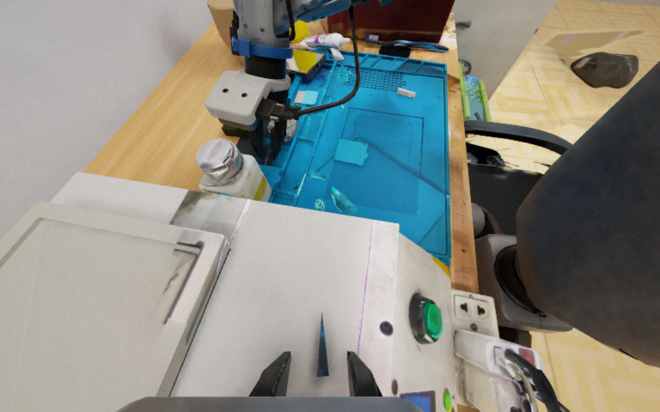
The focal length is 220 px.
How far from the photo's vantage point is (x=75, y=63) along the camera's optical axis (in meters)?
0.32

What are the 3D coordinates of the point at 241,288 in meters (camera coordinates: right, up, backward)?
(-0.062, -0.058, -0.153)

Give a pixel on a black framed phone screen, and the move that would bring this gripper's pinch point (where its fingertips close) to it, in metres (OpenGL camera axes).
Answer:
(299, 63), offset (-0.058, 0.375, -0.340)

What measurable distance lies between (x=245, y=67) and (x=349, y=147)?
7.19 inches

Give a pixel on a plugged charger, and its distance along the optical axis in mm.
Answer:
[488,395], 170 mm

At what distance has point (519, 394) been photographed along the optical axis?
16.3 cm

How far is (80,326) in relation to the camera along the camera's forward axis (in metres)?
0.13

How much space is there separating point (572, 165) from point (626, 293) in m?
0.11

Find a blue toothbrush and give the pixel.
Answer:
(368,38)

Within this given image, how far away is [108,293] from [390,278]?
0.18 m

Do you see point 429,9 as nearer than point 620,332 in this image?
No

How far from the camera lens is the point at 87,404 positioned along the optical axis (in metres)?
0.11

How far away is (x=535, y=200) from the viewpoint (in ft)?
0.79

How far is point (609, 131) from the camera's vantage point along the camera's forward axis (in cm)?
16.2

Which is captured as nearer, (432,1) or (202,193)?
(202,193)

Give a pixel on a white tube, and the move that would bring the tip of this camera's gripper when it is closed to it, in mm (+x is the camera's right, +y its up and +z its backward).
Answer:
[332,38], offset (10, 439, -356)

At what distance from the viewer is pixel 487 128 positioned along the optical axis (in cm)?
68.5

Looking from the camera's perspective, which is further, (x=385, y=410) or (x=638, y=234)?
(x=638, y=234)

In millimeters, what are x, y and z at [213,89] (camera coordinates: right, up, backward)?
(-118, 118, -221)

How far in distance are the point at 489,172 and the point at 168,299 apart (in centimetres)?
90.9

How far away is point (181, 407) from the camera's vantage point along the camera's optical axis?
0.082 ft

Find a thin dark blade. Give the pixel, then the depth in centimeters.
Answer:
(323, 361), 12.8 centimeters
